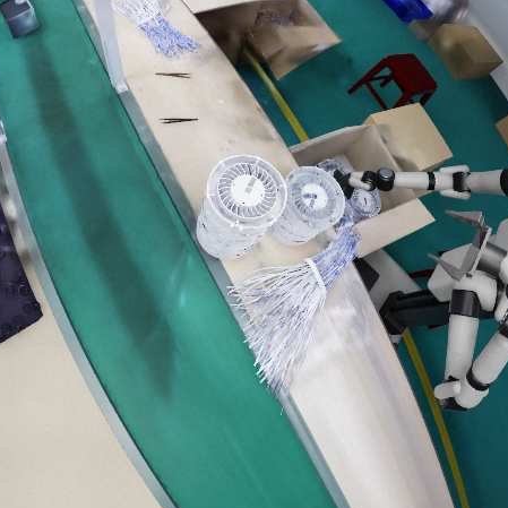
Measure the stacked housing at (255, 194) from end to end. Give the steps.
Actual span ≈ 16.3 cm
Opposite edges: (205, 194), (287, 194)
Span in pixels = 287 - 205 = 82 px
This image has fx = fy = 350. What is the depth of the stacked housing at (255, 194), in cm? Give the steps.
Distance from the camera = focal length × actual span / span in pixels = 350 × 16.3 / 82 = 69.6 cm
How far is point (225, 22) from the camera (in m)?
1.374
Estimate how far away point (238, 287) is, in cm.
88.7
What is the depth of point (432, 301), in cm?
114.1
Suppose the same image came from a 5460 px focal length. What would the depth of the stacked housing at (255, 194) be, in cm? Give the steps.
Distance from the camera = focal length × actual span / span in pixels = 5460 × 16.3 / 82 = 1085.3 cm
